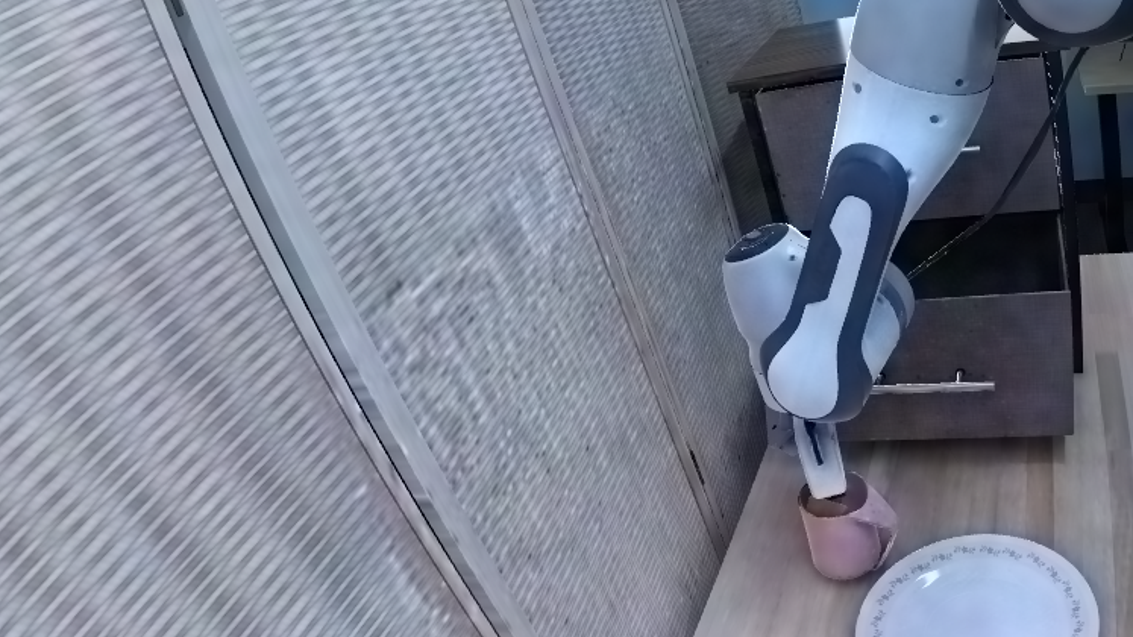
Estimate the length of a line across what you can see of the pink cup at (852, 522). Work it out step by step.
True span ≈ 9.8 cm
Endpoints: (808, 537), (893, 510)
Apparent span = √((893 − 808)² + (537 − 510)²) = 89 px
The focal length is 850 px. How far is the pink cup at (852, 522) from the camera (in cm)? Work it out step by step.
Distance = focal length × true span ÷ apparent span = 850 × 9.8 ÷ 89 = 93.6 cm
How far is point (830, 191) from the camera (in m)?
0.599
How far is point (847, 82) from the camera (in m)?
0.590
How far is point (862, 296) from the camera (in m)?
0.629
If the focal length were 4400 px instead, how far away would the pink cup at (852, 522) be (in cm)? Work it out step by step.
Distance = focal length × true span ÷ apparent span = 4400 × 9.8 ÷ 89 = 484.5 cm
